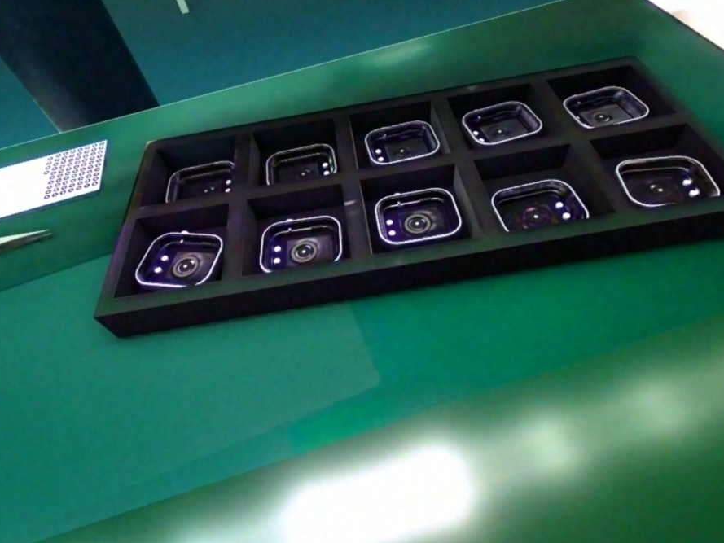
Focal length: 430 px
Operator: Please compute the straight-line distance between the white sheet @ (18, 196) and the spot at pixel (647, 447). Reply in plain English.
Robot: Measured point to point, the white sheet @ (18, 196) and the spot at pixel (647, 447) are 487 mm apart.
Operator: Tell me the distance from the viewpoint to the white sheet @ (18, 196). Reply in plain English.
Robot: The camera is separated from the white sheet @ (18, 196) by 376 mm.
Operator: 200 mm — is the spot at pixel (546, 105) closer than that to the camera?
Robot: no
Operator: More than 500 mm between the camera and the spot at pixel (522, 124)?
Robot: no
Operator: I want to know how far the spot at pixel (263, 123) is from the spot at pixel (546, 105). Reply in plain English.
Robot: The vector from the spot at pixel (263, 123) to the spot at pixel (546, 105) has a length of 219 mm.
Operator: Less than 220 mm from the camera: is that where the spot at pixel (196, 263) is?
Robot: no
Operator: The spot at pixel (294, 206) — depth? Reply in plain English.
Robot: Seen from the camera, the spot at pixel (294, 206) lies at a depth of 308 mm.
